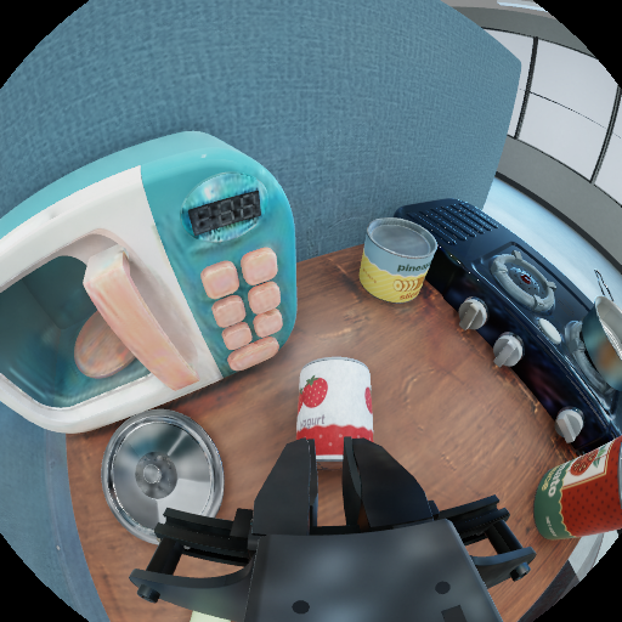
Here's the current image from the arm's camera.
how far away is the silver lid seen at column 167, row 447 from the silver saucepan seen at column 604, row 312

~41.2 cm

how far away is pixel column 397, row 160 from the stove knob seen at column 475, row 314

~18.6 cm

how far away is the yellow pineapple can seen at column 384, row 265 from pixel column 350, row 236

~10.4 cm

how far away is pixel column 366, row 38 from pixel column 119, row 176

~22.9 cm

